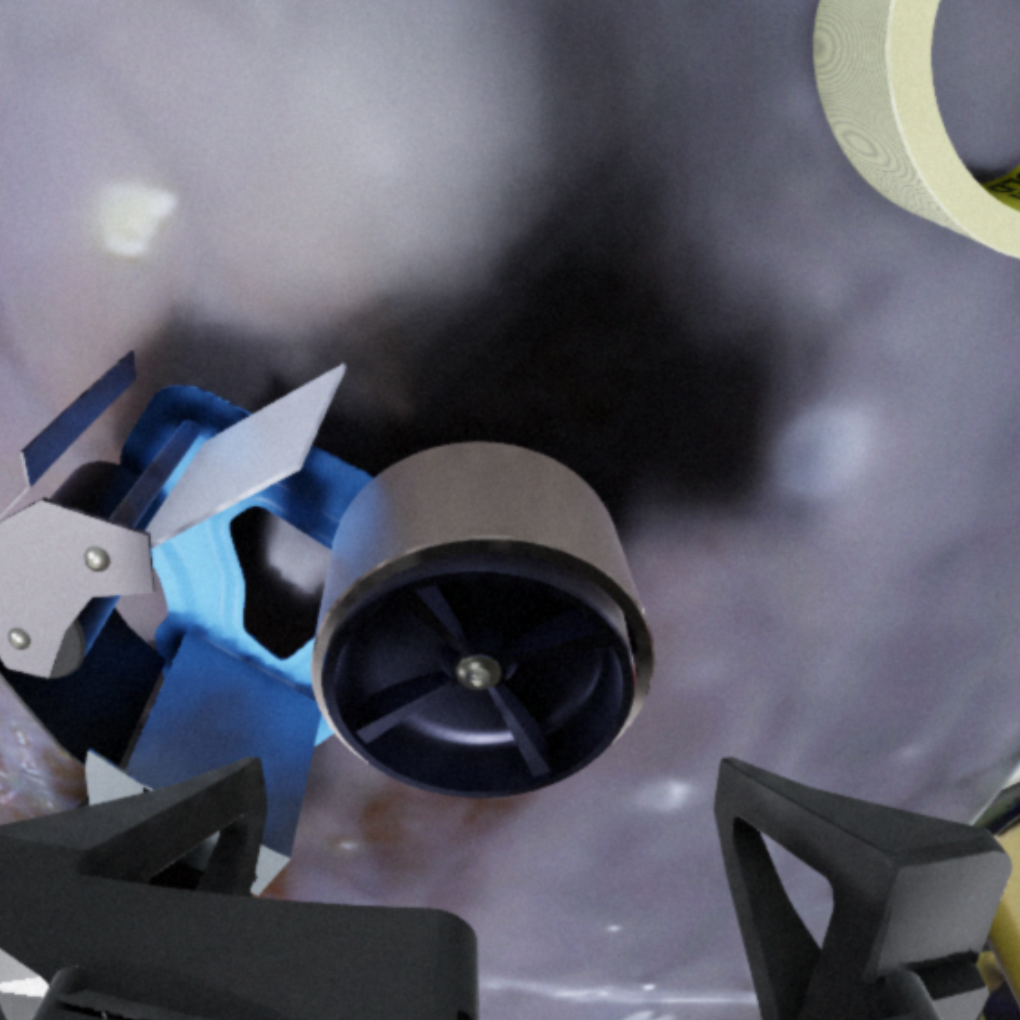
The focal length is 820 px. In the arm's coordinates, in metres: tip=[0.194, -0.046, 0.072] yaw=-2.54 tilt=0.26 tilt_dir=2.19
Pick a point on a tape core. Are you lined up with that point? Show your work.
Tape core: at (436, 523)
Where the gripper would land: (490, 680)
Gap right in the image ≈ -0.011 m
Gap up in the image ≈ 0.042 m
Image right, in the arm's axes = (cos(yaw), sin(yaw)) = (cos(-2.54), sin(-2.54)) = (-0.824, -0.566)
Image up, in the arm's axes = (-sin(yaw), cos(yaw)) = (0.566, -0.824)
Move = gap right × image right + gap up × image up = -0.011 × (-0.824, -0.566) + 0.042 × (0.566, -0.824) = (0.033, -0.028) m
New position = tip + move = (0.194, -0.046) + (0.033, -0.028) = (0.227, -0.074) m
Distance to move = √(0.033² + (-0.028)²) = 0.043 m
Lined up (within 0.02 m)? 0.043 ≥ 0.02, so no
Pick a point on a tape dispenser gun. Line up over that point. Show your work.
Tape dispenser gun: at (189, 501)
Where the gripper would land: (490, 680)
Gap right in the image ≈ -0.065 m
Gap up in the image ≈ 0.052 m
Image right, in the arm's axes = (cos(yaw), sin(yaw)) = (cos(-2.54), sin(-2.54)) = (-0.824, -0.566)
Image up, in the arm's axes = (-sin(yaw), cos(yaw)) = (0.566, -0.824)
Move = gap right × image right + gap up × image up = -0.065 × (-0.824, -0.566) + 0.052 × (0.566, -0.824) = (0.083, -0.006) m
New position = tip + move = (0.194, -0.046) + (0.083, -0.006) = (0.277, -0.052) m
Distance to move = √(0.083² + (-0.006)²) = 0.083 m
Lined up before moving (within 0.02 m)? 0.083 ≥ 0.02, so no
